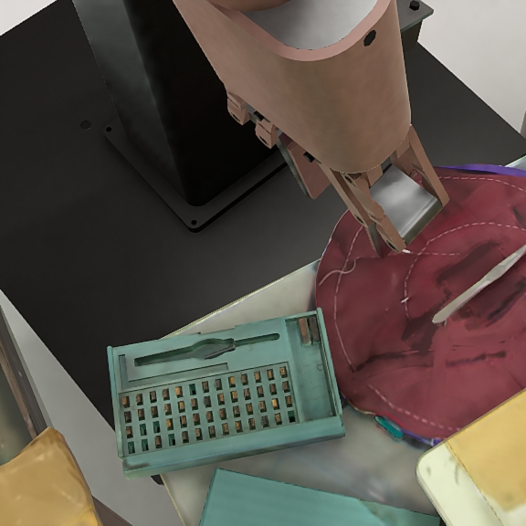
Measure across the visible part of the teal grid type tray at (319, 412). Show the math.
Actual span ≈ 12.0 cm
Opposite edges: (114, 414), (334, 373)
Apparent span = √((334 - 114)² + (414 - 373)²) = 224 px
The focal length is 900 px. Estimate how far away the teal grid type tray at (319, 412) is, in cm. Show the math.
Depth = focal length · actual span / apparent span = 900 · 12.0 / 224 = 48.2 cm
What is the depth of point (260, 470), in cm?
48.4
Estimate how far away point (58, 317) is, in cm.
96.4
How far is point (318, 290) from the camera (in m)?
0.515
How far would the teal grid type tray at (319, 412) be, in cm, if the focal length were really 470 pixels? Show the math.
Depth = focal length · actual span / apparent span = 470 · 12.0 / 224 = 25.2 cm
